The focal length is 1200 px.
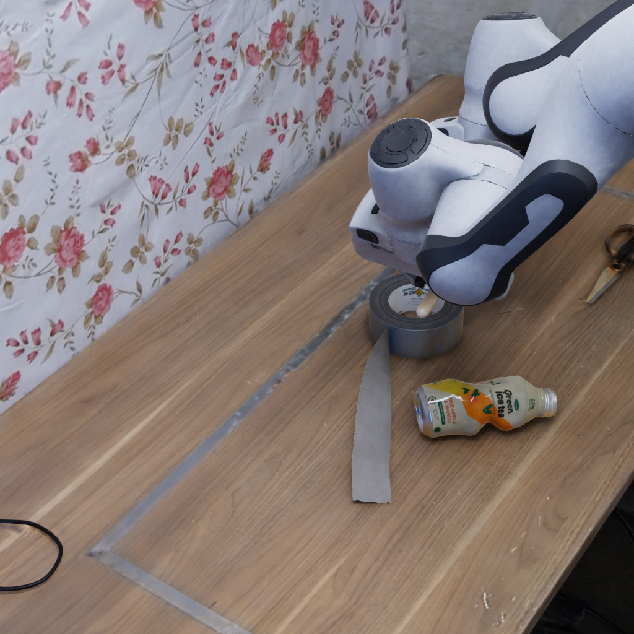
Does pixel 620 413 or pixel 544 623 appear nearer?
pixel 620 413

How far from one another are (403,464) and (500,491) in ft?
0.406

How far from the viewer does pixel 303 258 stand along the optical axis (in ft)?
6.071

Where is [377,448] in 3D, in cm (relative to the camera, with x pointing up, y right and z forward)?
(-16.5, 7.6, 151.0)

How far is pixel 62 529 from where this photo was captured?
143.0 cm

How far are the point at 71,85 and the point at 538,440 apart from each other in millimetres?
738

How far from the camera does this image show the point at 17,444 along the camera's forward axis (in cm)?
154.8

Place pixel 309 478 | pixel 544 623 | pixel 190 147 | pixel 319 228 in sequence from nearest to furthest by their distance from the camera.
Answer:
pixel 309 478
pixel 190 147
pixel 319 228
pixel 544 623

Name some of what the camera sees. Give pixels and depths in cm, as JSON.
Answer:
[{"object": "bottle", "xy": [519, 395], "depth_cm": 150.1}, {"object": "grey duct tape", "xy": [407, 342], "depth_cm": 163.8}]

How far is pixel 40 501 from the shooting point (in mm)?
1467

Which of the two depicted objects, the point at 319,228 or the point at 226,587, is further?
the point at 319,228

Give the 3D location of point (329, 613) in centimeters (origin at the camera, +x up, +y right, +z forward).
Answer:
(-32.5, 1.4, 131.9)

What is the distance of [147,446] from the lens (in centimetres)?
153.7

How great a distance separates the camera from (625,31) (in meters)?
1.014

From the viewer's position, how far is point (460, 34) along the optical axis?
225.9cm

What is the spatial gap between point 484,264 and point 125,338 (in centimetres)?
67.0

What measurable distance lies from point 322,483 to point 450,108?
97.2 cm

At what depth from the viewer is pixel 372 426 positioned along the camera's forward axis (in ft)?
5.042
